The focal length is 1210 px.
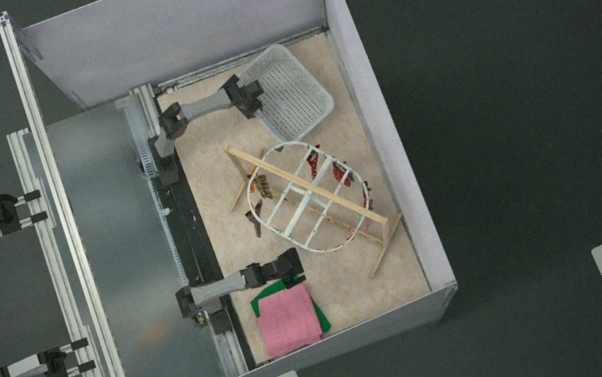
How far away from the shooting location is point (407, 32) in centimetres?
552.1

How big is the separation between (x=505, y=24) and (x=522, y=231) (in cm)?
95.6

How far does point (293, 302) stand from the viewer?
4.53m

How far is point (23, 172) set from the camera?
4.73 meters

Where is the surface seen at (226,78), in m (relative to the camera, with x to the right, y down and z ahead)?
(-0.294, -0.431, 4.742)

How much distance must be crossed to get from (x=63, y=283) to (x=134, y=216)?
1.217 feet

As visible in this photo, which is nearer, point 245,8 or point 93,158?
point 245,8

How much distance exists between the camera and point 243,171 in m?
4.48

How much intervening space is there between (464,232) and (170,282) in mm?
1430

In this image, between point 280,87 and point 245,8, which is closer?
point 245,8

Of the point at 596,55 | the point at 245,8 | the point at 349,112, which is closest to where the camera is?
the point at 245,8

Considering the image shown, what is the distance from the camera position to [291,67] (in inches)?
184.70

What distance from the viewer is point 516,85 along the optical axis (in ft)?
17.85

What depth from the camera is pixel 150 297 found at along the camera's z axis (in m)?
4.59

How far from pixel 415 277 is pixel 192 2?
132.5cm

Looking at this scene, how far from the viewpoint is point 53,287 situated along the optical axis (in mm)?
5403

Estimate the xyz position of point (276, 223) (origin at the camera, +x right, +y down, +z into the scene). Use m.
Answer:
(-0.095, 0.135, 4.621)
